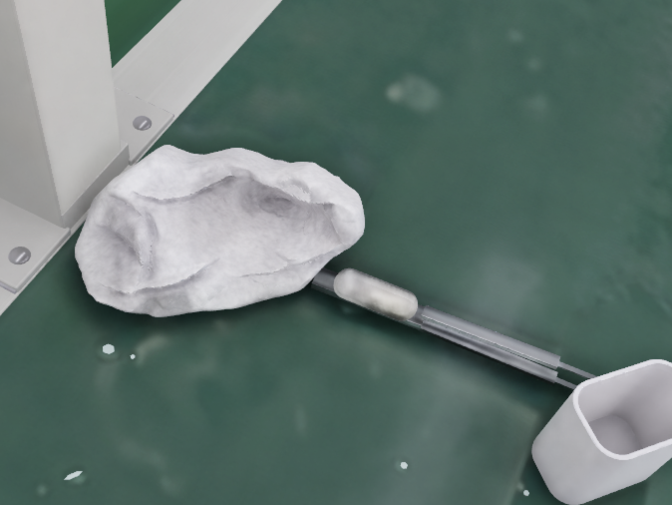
- depth of the small off-white cylinder at pixel (402, 302): 30.2 centimetres
- the spot at pixel (252, 267) depth from viewpoint: 30.8 centimetres
- the white container at pixel (611, 431) depth value: 30.3 centimetres
- depth of the spot at pixel (667, 9): 46.0 centimetres
- more remote of the spot at pixel (593, 166) and the spot at pixel (96, 209): the spot at pixel (593, 166)
- less depth (the spot at pixel (517, 231) vs the spot at pixel (87, 23)): the spot at pixel (87, 23)
- viewer distance to the spot at pixel (620, 120): 40.3 centimetres
